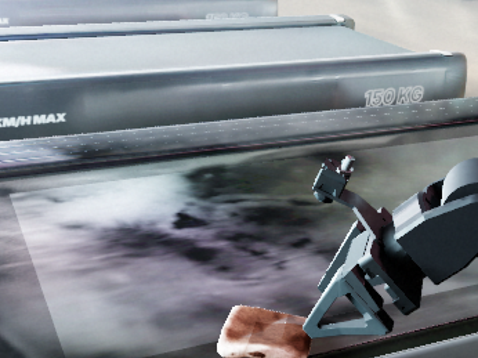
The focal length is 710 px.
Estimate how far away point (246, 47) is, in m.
2.22
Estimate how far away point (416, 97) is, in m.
2.09
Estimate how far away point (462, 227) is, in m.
0.56
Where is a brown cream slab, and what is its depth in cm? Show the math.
Position in the image: (286, 342)
Endpoints: (222, 329), (310, 342)
Apparent span = sqrt((310 - 222)^2 + (342 - 329)^2) = 89 px
Physical span ≈ 9.0 cm
Depth = focal length * physical span / apparent span = 710 * 9.0 / 89 = 71.8 cm
